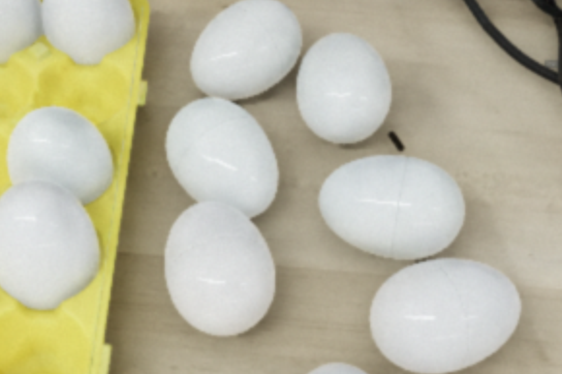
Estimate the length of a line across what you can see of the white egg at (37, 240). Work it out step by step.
Real size ≈ 5.0 cm
Edges: (5, 191), (74, 296)
Size in the image = sqrt((74 - 5)^2 + (296 - 191)^2) = 126 px
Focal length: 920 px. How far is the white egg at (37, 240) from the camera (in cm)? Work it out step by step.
Distance from the camera = focal length * real size / size in the image = 920 * 5.0 / 126 = 36.5 cm
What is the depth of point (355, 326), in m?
0.397
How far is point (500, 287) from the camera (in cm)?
36.2
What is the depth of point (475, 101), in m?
0.475
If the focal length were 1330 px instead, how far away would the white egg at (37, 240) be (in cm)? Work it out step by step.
Distance from the camera = focal length * real size / size in the image = 1330 * 5.0 / 126 = 52.8 cm
